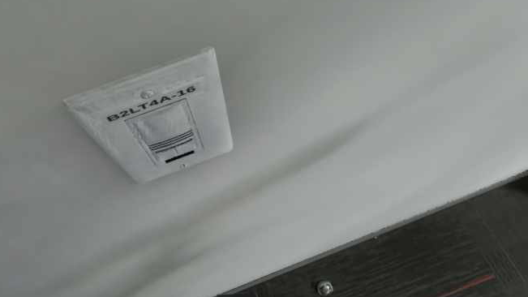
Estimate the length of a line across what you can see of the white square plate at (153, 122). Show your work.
Actual size ≈ 7.5 cm
Endpoints: (98, 143), (223, 98)
Size in the image = sqrt((223 - 98)^2 + (143 - 98)^2) = 133 px
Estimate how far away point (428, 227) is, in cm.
122.0
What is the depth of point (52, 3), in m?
0.141
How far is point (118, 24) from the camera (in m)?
0.160
